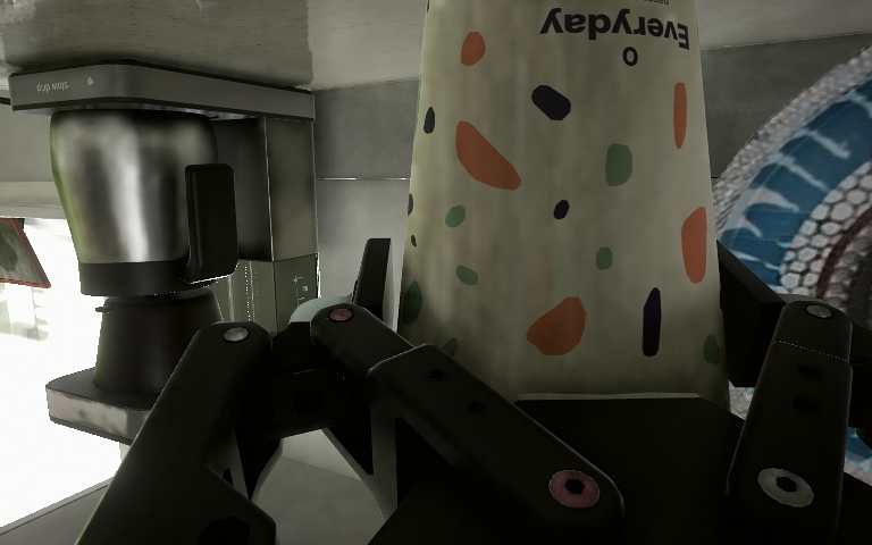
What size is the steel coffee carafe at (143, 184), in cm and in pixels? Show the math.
Actual span ≈ 17.1 cm
Endpoints: (139, 109), (149, 295)
Span in the image = √((149 − 139)² + (295 − 109)²) = 186 px
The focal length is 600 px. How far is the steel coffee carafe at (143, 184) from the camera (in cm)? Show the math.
Depth = focal length × actual span / span in the image = 600 × 17.1 / 186 = 55.2 cm
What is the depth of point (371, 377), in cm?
9.4
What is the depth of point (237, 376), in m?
0.098
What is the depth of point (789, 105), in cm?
34.9
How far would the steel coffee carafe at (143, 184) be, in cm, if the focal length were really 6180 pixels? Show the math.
Depth = focal length × actual span / span in the image = 6180 × 17.1 / 186 = 568.2 cm
